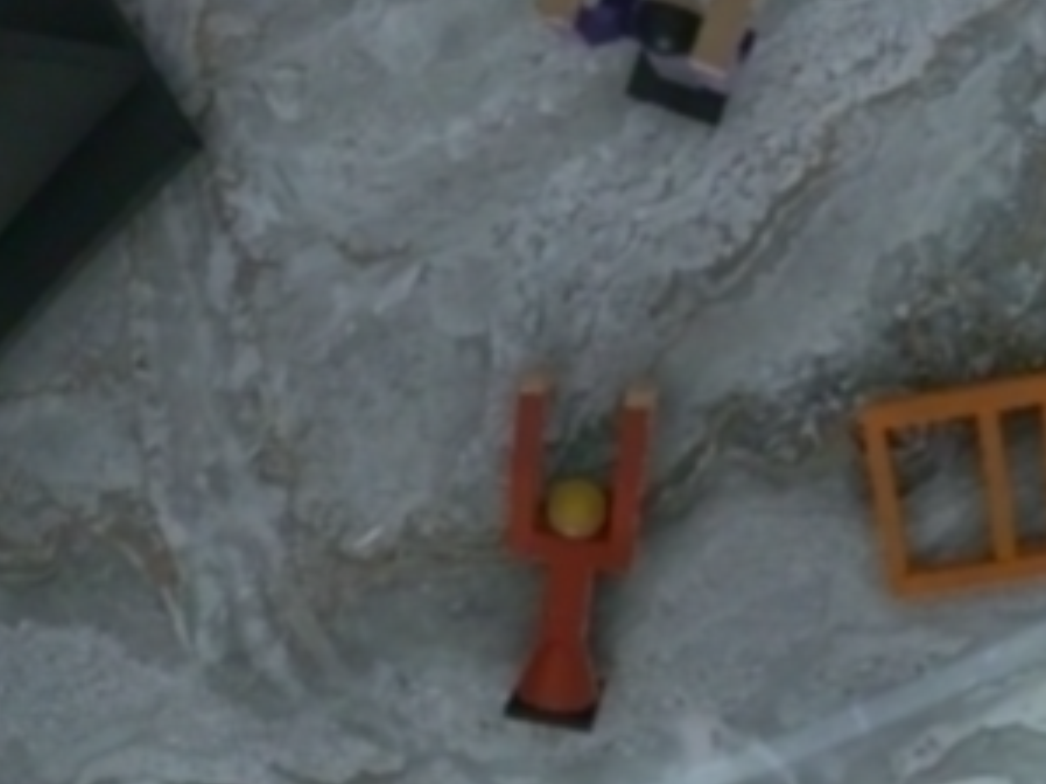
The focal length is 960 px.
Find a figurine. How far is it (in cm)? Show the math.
Pixel: (561, 649)
Edge pixels: (507, 539), (632, 557)
Size in the image = √((632 − 507)² + (557 − 539)²) = 126 px
Physical size ≈ 2.6 cm
Depth = focal length × physical size / size in the image = 960 × 2.6 / 126 = 19.8 cm
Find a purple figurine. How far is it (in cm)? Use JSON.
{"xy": [704, 47], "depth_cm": 10.9}
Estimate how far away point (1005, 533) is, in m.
0.193
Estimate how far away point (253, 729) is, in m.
0.240
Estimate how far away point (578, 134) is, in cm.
18.5
